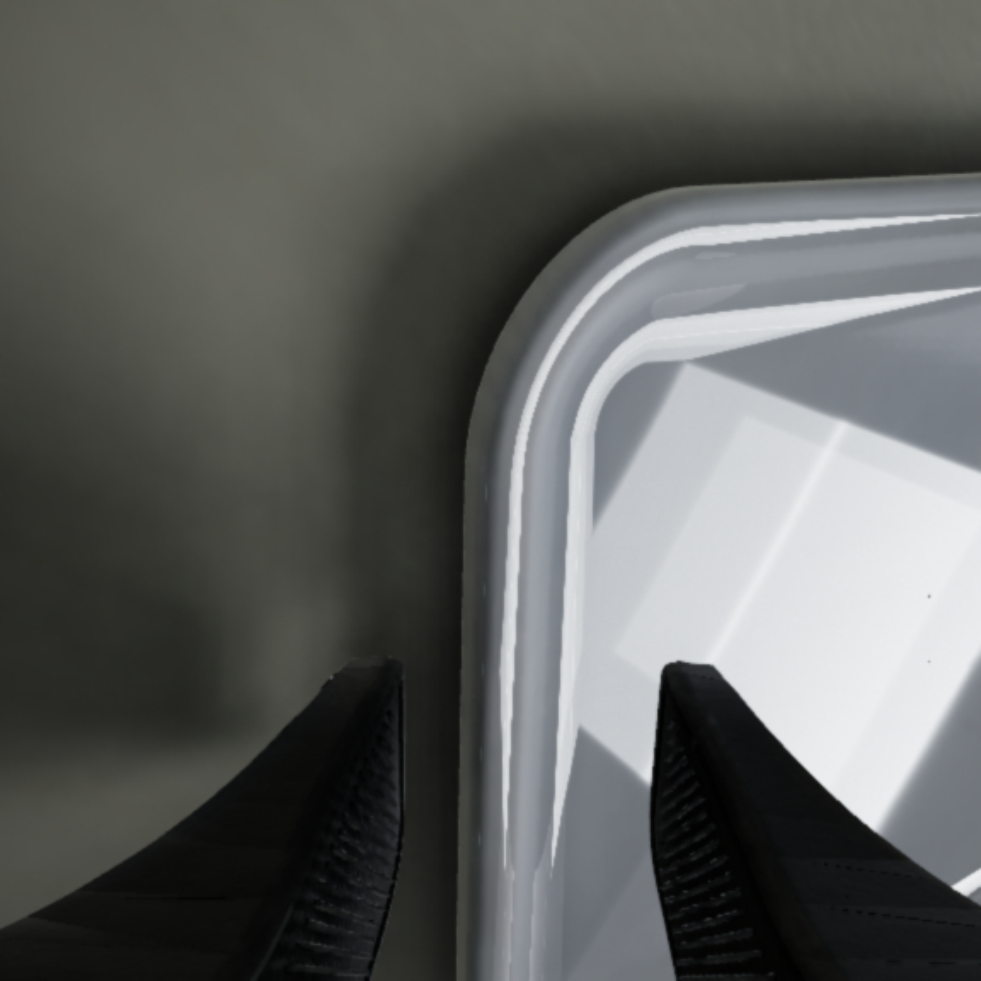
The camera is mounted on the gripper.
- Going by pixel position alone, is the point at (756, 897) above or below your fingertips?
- Below.
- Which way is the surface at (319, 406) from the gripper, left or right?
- Left.
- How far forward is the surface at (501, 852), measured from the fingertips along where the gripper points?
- 1.0 cm.
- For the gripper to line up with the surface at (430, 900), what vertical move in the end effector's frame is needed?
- Down 4.3 cm.
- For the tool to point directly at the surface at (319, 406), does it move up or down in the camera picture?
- Up.
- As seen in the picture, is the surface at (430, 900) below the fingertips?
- Yes.
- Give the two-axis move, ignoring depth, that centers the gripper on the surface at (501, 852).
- Left 0.4 cm; down 2.6 cm.
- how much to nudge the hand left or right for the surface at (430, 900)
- Left 1.5 cm.
